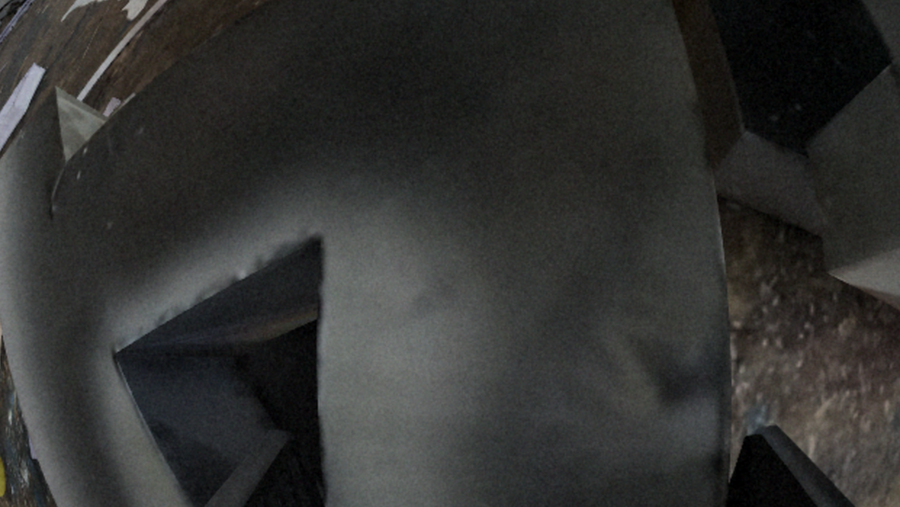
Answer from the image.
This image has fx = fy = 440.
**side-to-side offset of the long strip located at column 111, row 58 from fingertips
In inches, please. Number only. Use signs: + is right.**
-13.7

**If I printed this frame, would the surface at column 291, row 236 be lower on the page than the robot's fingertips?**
No

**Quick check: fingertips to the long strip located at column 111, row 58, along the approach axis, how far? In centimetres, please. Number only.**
21.1

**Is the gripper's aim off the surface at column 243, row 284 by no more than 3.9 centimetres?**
No

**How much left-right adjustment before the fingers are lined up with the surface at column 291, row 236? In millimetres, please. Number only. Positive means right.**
-45

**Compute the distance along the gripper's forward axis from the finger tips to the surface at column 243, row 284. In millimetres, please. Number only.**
7

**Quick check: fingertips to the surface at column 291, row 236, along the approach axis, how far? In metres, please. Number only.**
0.007

